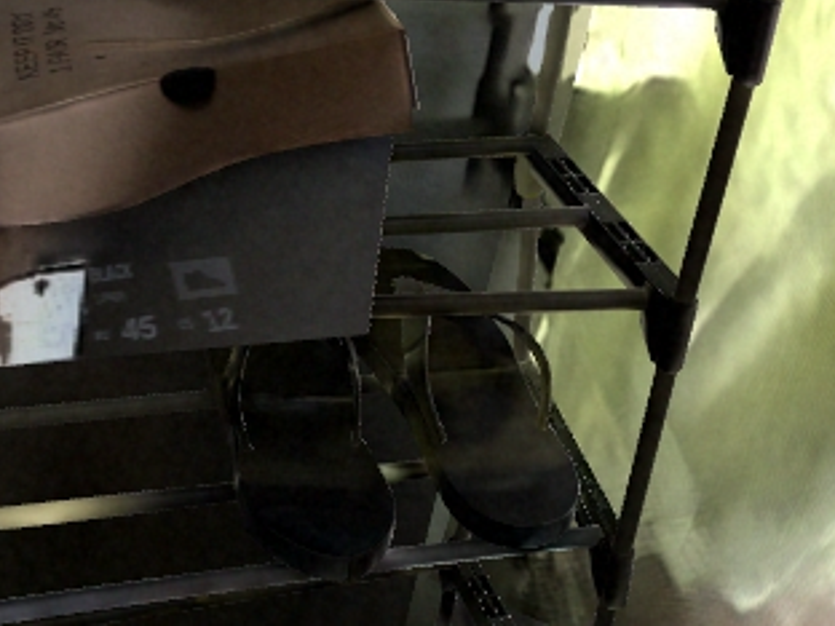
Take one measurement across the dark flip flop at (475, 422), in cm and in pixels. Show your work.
True span ~ 9.6 cm
Edges: (420, 454), (551, 379)
Apparent span = sqrt((551 - 420)**2 + (454 - 379)**2) = 151 px
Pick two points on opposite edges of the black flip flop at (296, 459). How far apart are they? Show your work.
True span ~ 8.4 cm
Edges: (233, 474), (366, 444)
Apparent span = sqrt((366 - 233)**2 + (474 - 444)**2) = 136 px
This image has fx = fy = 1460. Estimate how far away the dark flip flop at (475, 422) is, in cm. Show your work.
Depth = focal length * true span / apparent span = 1460 * 9.6 / 151 = 92.8 cm
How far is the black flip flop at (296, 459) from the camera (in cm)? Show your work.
Depth = focal length * true span / apparent span = 1460 * 8.4 / 136 = 90.2 cm
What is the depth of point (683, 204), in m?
1.09
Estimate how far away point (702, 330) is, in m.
1.12
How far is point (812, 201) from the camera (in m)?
1.11
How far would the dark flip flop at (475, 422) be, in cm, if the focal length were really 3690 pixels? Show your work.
Depth = focal length * true span / apparent span = 3690 * 9.6 / 151 = 234.6 cm
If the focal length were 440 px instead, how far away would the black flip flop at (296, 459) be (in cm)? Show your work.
Depth = focal length * true span / apparent span = 440 * 8.4 / 136 = 27.2 cm
